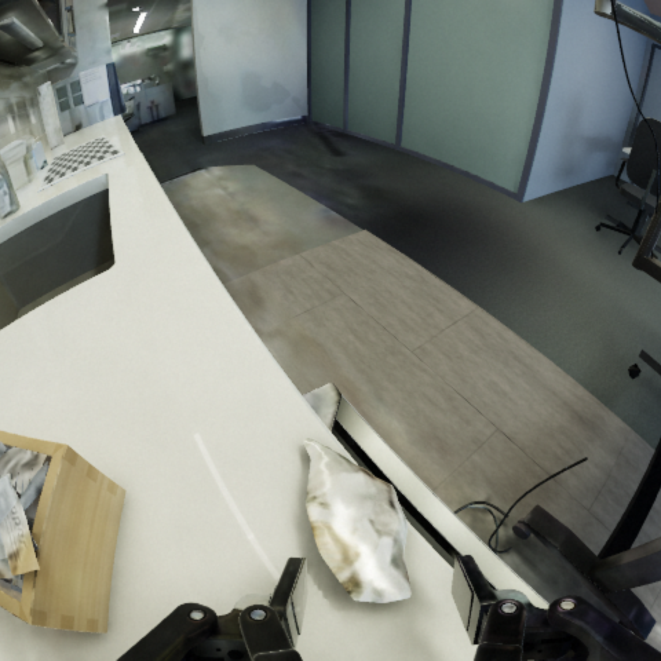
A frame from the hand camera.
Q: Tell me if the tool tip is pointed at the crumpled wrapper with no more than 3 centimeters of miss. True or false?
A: true
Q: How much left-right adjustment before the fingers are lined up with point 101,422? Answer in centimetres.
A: About 19.0 centimeters to the left, I think.
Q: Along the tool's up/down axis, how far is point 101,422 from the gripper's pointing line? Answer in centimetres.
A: Moving 4.7 centimeters up aligns it.
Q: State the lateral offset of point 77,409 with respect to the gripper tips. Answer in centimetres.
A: It's 21.9 centimeters to the left.
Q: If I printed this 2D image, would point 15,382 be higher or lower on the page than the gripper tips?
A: In the 2D image, point 15,382 appears higher than the gripper tips.
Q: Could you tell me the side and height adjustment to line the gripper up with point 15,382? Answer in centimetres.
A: Move 32.3 centimeters to the left and 6.5 centimeters up.
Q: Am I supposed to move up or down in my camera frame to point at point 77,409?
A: Needs to go up.
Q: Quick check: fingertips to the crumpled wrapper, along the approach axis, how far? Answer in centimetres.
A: Looks like 1.5 centimeters.
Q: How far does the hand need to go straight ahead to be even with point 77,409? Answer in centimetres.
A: Something like 6.2 centimeters.
